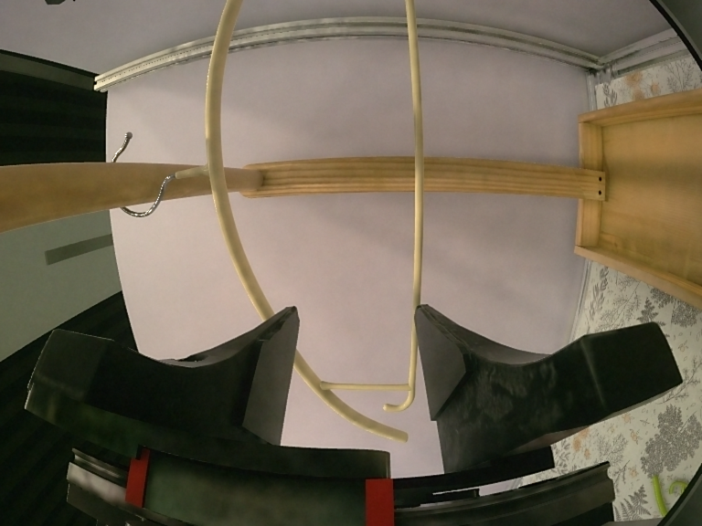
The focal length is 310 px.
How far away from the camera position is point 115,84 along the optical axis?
419 millimetres

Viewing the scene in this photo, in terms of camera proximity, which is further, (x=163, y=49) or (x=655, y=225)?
(x=163, y=49)

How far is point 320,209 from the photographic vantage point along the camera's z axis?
48.4cm

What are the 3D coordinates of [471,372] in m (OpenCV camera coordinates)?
(0.033, 0.030, 0.078)

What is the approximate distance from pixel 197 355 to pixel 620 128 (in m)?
0.575

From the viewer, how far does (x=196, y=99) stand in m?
0.440

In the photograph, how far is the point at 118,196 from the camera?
14.0 cm

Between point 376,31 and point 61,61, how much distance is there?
540 mm

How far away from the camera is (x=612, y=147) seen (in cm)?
35.3

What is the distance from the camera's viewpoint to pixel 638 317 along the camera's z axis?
0.323 m

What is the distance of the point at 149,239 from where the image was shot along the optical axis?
1.663 ft

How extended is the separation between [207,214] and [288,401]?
1.292ft

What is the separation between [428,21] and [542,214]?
373 millimetres

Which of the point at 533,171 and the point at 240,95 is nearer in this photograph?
the point at 533,171

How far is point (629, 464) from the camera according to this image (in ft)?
0.891

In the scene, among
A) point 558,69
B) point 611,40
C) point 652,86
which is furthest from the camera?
point 558,69

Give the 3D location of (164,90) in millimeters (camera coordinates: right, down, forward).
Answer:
(-338, -312, 435)
